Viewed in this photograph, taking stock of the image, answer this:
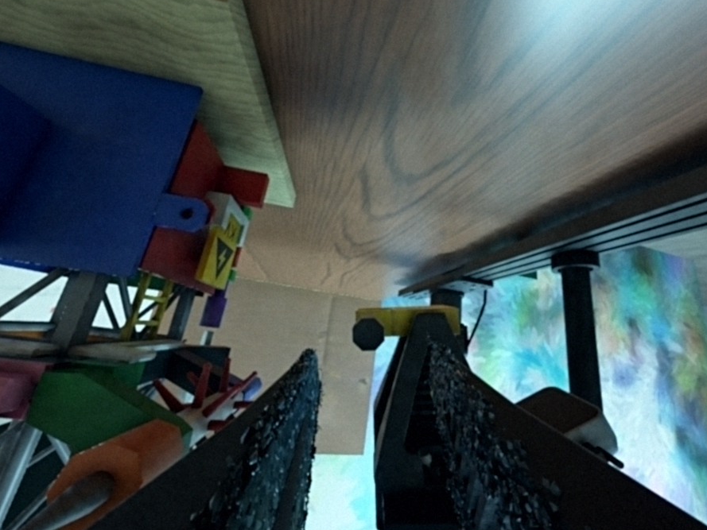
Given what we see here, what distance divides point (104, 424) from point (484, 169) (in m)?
0.275

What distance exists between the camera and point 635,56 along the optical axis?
114 mm

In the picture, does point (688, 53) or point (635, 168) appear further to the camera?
point (635, 168)

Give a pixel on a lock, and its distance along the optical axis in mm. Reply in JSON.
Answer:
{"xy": [398, 322], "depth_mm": 129}

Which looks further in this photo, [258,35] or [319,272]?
[319,272]

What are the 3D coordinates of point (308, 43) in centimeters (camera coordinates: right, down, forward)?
(-2.3, -12.1, 14.0)

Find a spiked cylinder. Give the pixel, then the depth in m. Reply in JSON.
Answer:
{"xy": [203, 414], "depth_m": 0.127}

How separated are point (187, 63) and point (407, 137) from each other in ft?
0.463

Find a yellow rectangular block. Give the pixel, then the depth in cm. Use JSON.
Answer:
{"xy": [219, 260], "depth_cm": 18.7}

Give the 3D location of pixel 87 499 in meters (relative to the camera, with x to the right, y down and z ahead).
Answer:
(-0.069, 0.062, 0.068)

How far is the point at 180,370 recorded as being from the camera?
18.2cm

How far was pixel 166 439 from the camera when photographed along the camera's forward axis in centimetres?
9.3

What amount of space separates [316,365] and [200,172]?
0.154 metres

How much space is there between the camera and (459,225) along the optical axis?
0.307 metres

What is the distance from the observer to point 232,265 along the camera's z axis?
231mm

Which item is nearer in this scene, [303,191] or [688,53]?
[688,53]

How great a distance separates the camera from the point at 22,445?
115 millimetres

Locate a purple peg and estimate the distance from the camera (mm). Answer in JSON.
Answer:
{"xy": [215, 313], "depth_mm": 216}

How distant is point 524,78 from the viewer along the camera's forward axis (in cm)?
13.4

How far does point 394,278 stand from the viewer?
2.108 feet

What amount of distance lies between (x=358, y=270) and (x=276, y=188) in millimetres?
378
